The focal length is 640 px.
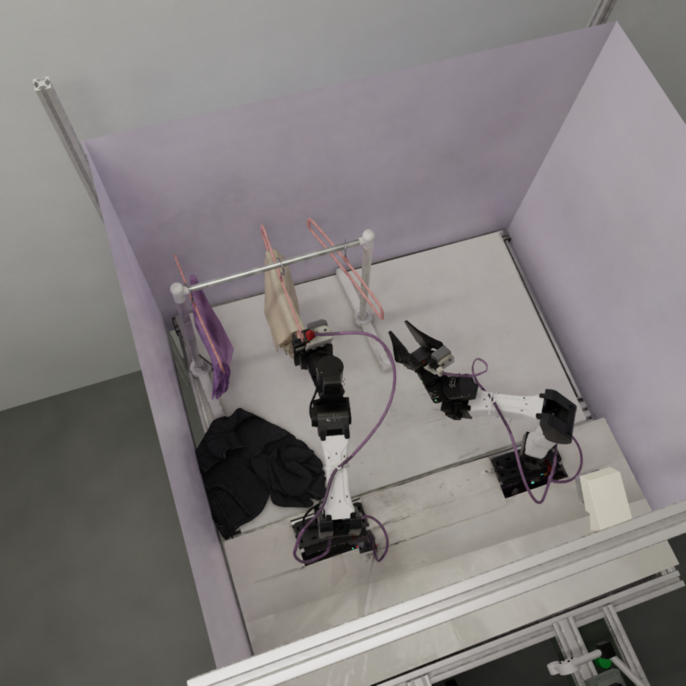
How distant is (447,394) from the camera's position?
5.089 feet

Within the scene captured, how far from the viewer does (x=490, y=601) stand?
0.840 meters

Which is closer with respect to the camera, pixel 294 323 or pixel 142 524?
pixel 294 323

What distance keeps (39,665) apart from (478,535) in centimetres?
167.7

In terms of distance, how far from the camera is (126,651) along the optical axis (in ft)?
7.723

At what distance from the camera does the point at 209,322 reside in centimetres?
171.5

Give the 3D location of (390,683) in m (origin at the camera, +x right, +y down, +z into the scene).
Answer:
(0.123, 0.888, 1.676)

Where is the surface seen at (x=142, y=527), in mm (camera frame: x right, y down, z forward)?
(-788, 725, 2525)

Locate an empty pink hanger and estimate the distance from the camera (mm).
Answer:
[366, 287], 1637 mm

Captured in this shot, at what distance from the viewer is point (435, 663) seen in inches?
66.96

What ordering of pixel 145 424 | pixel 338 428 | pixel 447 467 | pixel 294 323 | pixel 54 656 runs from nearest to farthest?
1. pixel 338 428
2. pixel 294 323
3. pixel 447 467
4. pixel 54 656
5. pixel 145 424

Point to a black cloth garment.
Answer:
[277,465]

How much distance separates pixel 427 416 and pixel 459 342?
0.898ft

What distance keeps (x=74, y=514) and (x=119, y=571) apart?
29.0cm

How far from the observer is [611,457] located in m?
1.947

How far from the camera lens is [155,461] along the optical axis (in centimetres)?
262.7

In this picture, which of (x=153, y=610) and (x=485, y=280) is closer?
(x=485, y=280)

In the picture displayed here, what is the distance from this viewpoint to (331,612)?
1735mm

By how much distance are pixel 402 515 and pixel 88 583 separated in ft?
4.414
